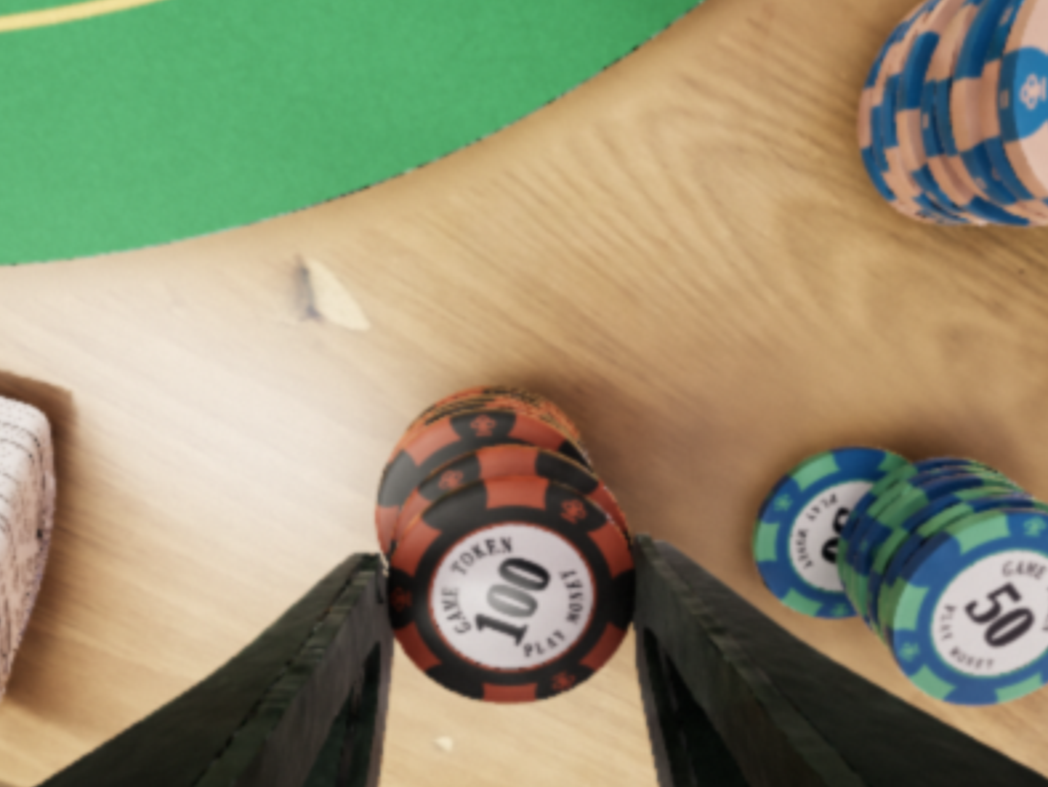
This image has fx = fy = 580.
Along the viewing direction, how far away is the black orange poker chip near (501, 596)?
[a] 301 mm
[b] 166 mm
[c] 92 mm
c

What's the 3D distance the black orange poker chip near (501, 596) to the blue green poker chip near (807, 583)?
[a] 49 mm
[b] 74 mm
b

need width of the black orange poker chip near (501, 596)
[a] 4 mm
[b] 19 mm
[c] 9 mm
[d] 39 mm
d

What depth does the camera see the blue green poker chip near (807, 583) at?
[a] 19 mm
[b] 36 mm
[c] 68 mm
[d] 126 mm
d

